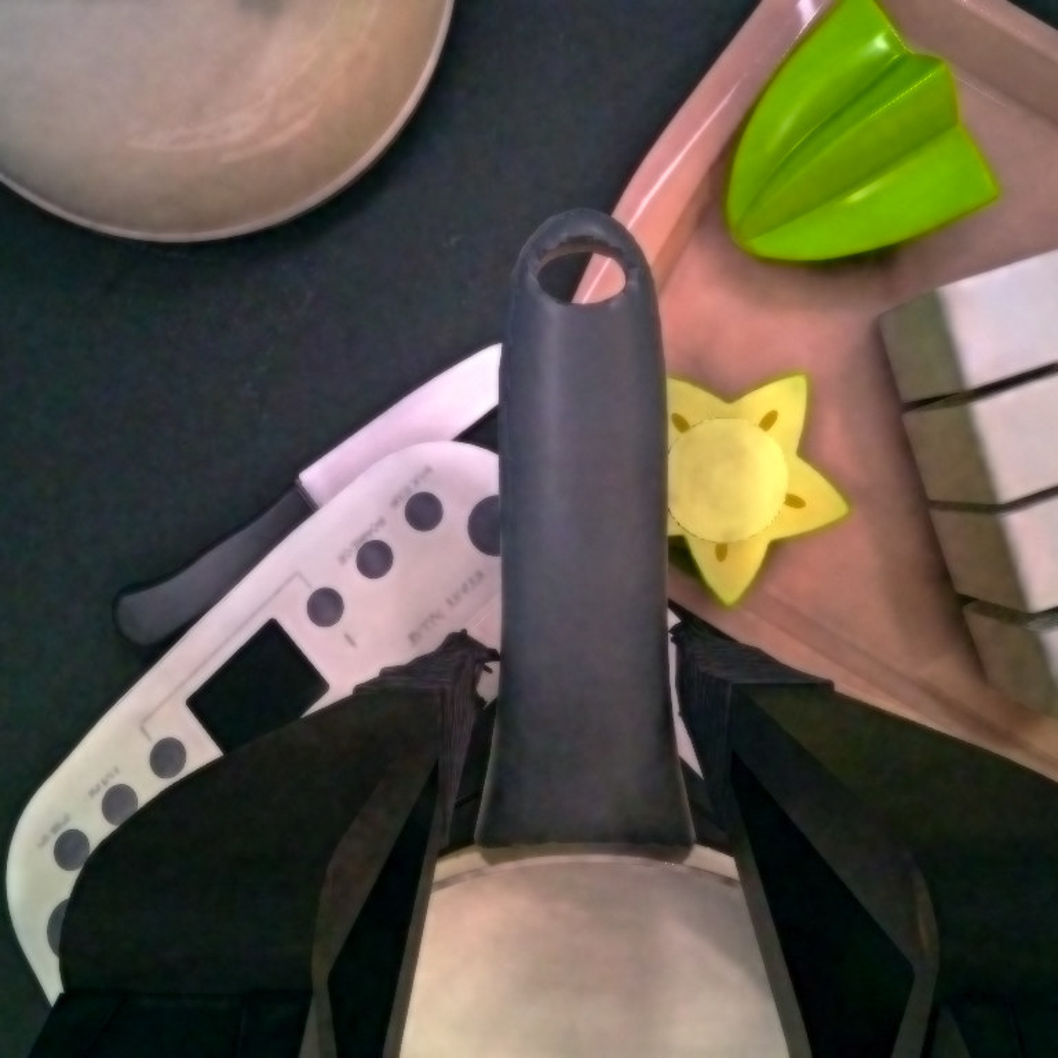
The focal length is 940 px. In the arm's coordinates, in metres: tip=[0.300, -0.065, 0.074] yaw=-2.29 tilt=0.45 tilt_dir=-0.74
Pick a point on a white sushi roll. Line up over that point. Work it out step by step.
White sushi roll: pixel (1011, 324)
Spot straight below the gripper: (575, 612)
Offset right in the image ≈ 0.084 m
Offset up in the image ≈ 0.058 m
Image right, in the arm's axes = (cos(yaw), sin(yaw)) = (cos(-2.29), sin(-2.29)) = (-0.659, -0.752)
Image up, in the arm's axes = (-sin(yaw), cos(yaw)) = (0.752, -0.659)
Move = offset right × image right + offset up × image up = 0.084 × (-0.659, -0.752) + 0.058 × (0.752, -0.659) = (-0.012, -0.101) m
New position = tip + move = (0.300, -0.065) + (-0.012, -0.101) = (0.288, -0.166) m
Length of the move = √((-0.012)² + (-0.101)²) = 0.102 m
Lined up before the move (within 0.02 m)? 0.102 ≥ 0.02, so no
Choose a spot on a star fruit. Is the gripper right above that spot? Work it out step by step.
Star fruit: pixel (736, 442)
Spot straight below the gripper: (575, 612)
Offset right in the image ≈ 0.032 m
Offset up in the image ≈ 0.035 m
Image right, in the arm's axes = (cos(yaw), sin(yaw)) = (cos(-2.29), sin(-2.29)) = (-0.659, -0.752)
Image up, in the arm's axes = (-sin(yaw), cos(yaw)) = (0.752, -0.659)
Move = offset right × image right + offset up × image up = 0.032 × (-0.659, -0.752) + 0.035 × (0.752, -0.659) = (0.005, -0.047) m
New position = tip + move = (0.300, -0.065) + (0.005, -0.047) = (0.305, -0.112) m
Length of the move = √(0.005² + (-0.047)²) = 0.047 m
Lined up (within 0.02 m)? 0.047 ≥ 0.02, so no
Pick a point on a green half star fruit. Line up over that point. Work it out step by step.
Green half star fruit: pixel (861, 172)
Spot straight below the gripper: (575, 612)
Offset right in the image ≈ 0.056 m
Offset up in the image ≈ 0.088 m
Image right, in the arm's axes = (cos(yaw), sin(yaw)) = (cos(-2.29), sin(-2.29)) = (-0.659, -0.752)
Image up, in the arm's axes = (-sin(yaw), cos(yaw)) = (0.752, -0.659)
Move = offset right × image right + offset up × image up = 0.056 × (-0.659, -0.752) + 0.088 × (0.752, -0.659) = (0.029, -0.100) m
New position = tip + move = (0.300, -0.065) + (0.029, -0.100) = (0.329, -0.165) m
Length of the move = √(0.029² + (-0.100)²) = 0.104 m
Lined up before the move (within 0.02 m)? 0.104 ≥ 0.02, so no
